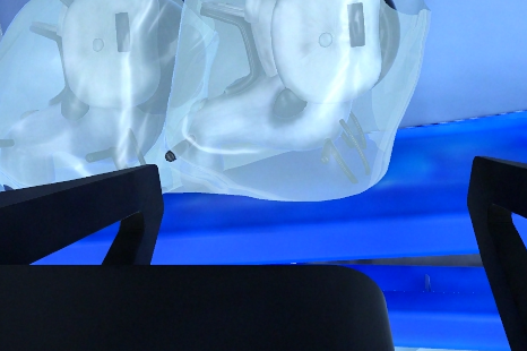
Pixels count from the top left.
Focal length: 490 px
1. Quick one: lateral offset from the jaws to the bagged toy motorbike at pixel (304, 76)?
Left: 0.4 cm
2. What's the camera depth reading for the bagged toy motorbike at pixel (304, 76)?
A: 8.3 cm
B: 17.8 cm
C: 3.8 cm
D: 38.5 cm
B
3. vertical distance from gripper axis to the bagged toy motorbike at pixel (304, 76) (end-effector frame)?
Up: 1.1 cm
